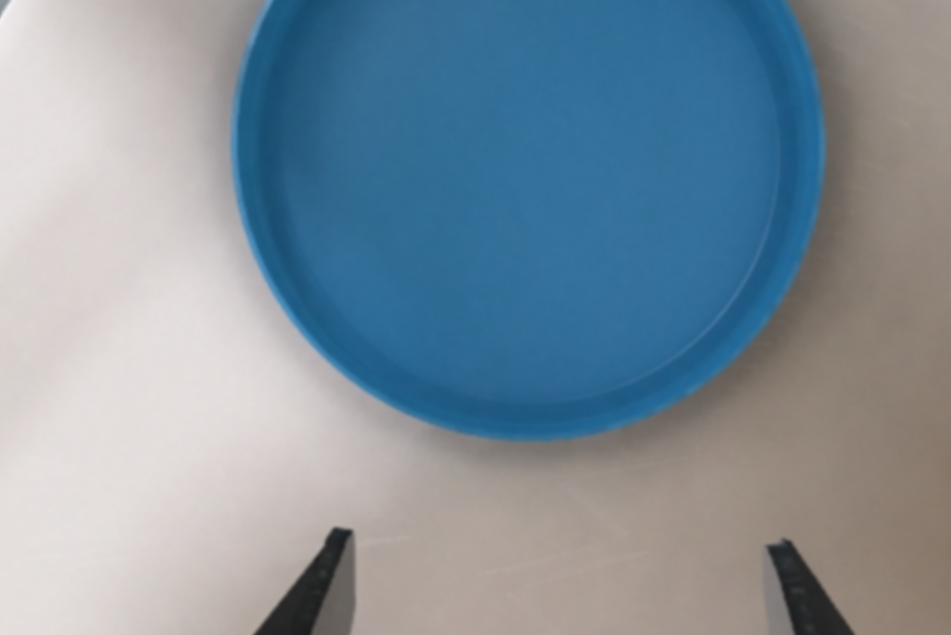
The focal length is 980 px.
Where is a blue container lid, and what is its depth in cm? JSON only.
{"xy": [547, 99], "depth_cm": 23.3}
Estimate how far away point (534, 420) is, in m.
0.23
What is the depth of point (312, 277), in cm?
23.0
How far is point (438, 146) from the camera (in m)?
0.23
